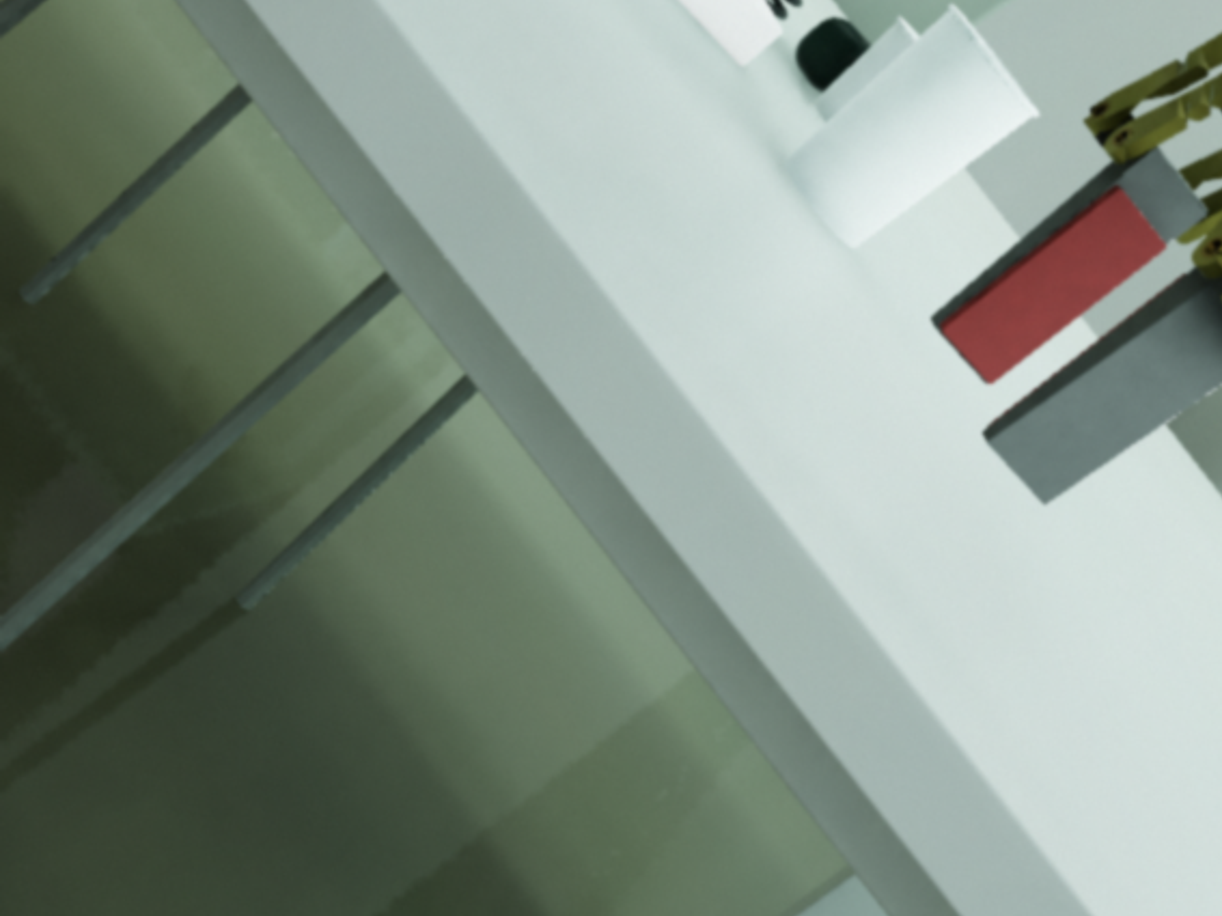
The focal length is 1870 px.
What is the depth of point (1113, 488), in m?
0.95
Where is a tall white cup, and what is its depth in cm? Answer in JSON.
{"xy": [865, 177], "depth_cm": 73.1}
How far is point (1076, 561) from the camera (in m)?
0.71
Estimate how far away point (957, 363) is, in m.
0.79
